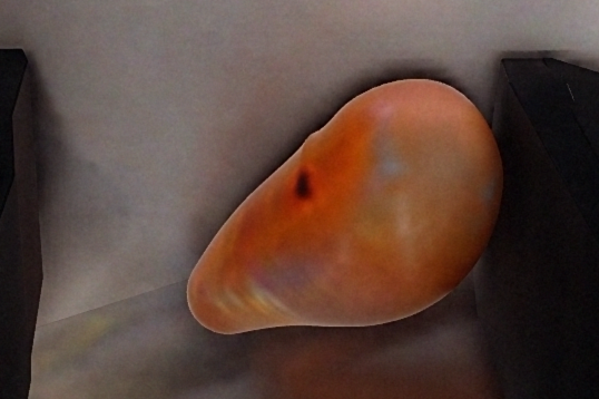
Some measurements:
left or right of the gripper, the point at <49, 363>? From the hand's current position, the point at <49, 363> is to the left.
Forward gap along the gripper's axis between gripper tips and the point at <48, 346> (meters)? Counting only the direction the gripper points, the point at <48, 346> is ahead of the jaw tips by 0.007 m.
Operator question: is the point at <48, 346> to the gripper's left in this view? yep
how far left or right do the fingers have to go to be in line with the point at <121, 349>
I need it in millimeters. Centering the tool tip on the point at <121, 349> calls for a sideways translation of 14 mm to the left.
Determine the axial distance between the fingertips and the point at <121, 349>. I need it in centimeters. The fingertips would draw even with the point at <121, 349> after a forward move of 0.6 cm.
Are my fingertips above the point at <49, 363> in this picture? Yep.
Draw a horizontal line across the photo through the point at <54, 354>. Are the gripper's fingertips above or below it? In the photo, the gripper's fingertips are above the point at <54, 354>.
